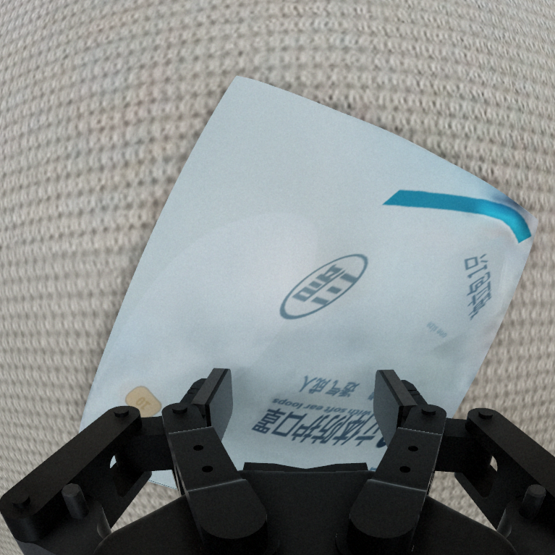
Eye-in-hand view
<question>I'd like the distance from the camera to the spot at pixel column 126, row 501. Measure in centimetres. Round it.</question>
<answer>Around 9 centimetres.</answer>
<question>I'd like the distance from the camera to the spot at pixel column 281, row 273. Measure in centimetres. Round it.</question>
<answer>Around 16 centimetres.</answer>
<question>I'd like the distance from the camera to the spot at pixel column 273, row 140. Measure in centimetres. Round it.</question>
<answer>Around 16 centimetres.</answer>
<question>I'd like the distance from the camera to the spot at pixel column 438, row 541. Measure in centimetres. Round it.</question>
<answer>Around 5 centimetres.</answer>
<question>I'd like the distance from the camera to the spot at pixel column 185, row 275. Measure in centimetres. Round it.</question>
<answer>Around 16 centimetres.</answer>
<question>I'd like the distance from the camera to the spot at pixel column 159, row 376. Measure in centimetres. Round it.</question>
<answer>Around 17 centimetres.</answer>
